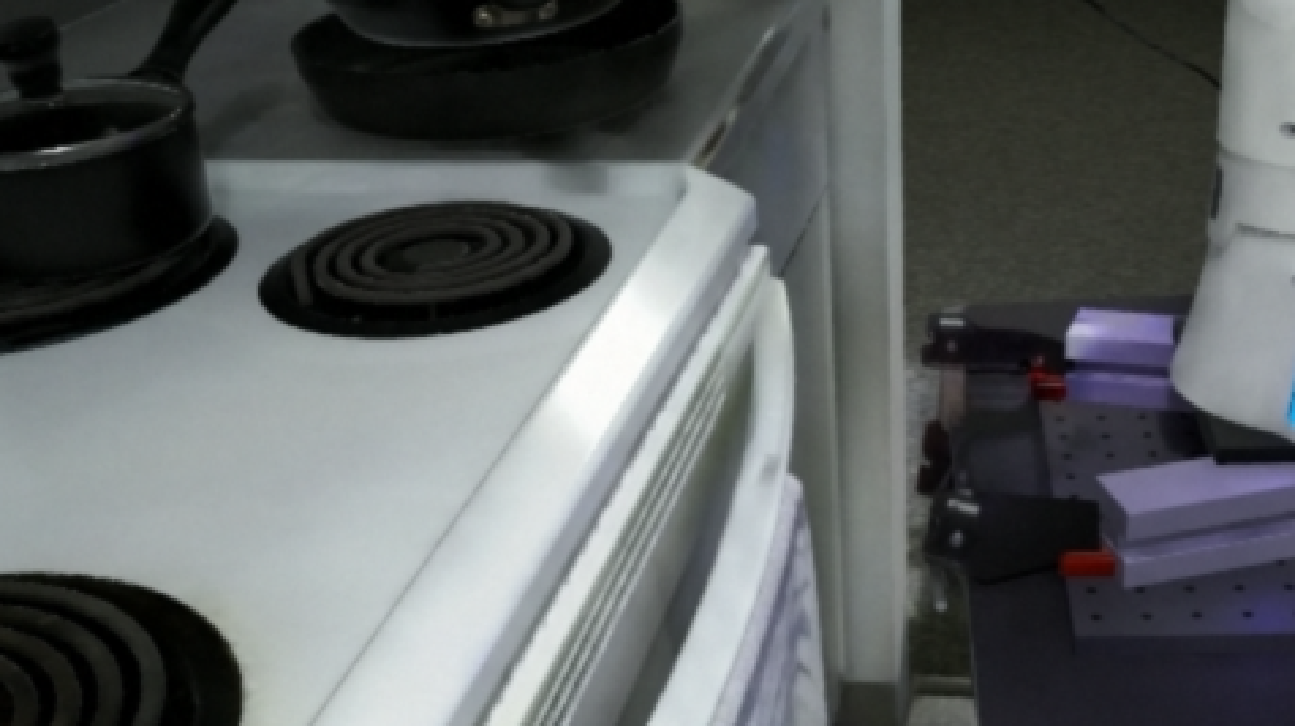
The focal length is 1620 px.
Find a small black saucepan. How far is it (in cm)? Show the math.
Pixel: (123, 205)
Opposite edges: (61, 163), (79, 276)
Size in pixels = √((79 − 61)² + (276 − 163)²) = 114 px
Actual size ≈ 5.9 cm
Distance from the camera = focal length × actual size ÷ size in pixels = 1620 × 5.9 ÷ 114 = 83.8 cm
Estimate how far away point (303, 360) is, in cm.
78.7
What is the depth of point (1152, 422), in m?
1.013
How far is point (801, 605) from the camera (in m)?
0.795
